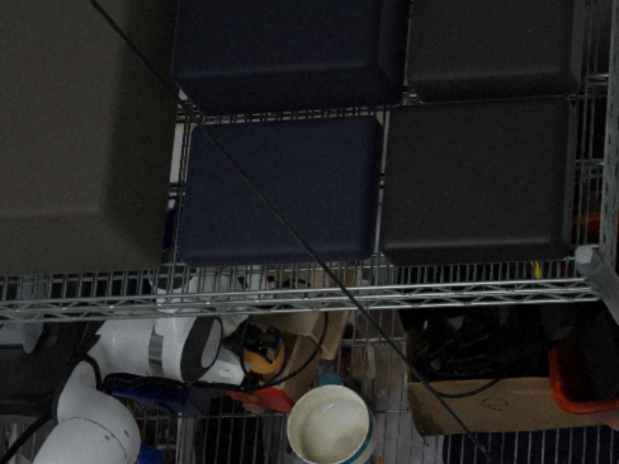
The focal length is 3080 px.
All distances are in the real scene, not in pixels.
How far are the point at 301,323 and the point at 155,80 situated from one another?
2.720 feet

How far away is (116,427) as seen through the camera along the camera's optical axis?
4.00 m

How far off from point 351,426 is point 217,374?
0.30 metres

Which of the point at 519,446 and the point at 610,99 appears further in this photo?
the point at 519,446

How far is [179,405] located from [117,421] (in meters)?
0.48

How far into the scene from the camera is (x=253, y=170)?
3.70 meters

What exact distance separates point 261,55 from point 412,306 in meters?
0.35

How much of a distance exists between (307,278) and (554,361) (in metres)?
0.62

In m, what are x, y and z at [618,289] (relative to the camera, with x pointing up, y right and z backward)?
(-0.067, 0.360, -3.600)

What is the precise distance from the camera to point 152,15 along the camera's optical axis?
3.74 meters

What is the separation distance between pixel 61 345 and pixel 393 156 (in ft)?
3.03

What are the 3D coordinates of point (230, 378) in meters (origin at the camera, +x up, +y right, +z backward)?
(-0.204, -0.110, -4.291)

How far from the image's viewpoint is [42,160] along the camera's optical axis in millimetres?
3621

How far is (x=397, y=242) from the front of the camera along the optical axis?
3577 millimetres

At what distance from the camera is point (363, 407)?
177.75 inches

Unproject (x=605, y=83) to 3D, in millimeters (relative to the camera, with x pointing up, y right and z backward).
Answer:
(177, 351, -3666)

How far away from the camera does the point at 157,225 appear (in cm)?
372.4

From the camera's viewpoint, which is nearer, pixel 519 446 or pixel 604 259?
pixel 604 259

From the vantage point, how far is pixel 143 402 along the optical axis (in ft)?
15.10

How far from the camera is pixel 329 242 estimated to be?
11.904ft
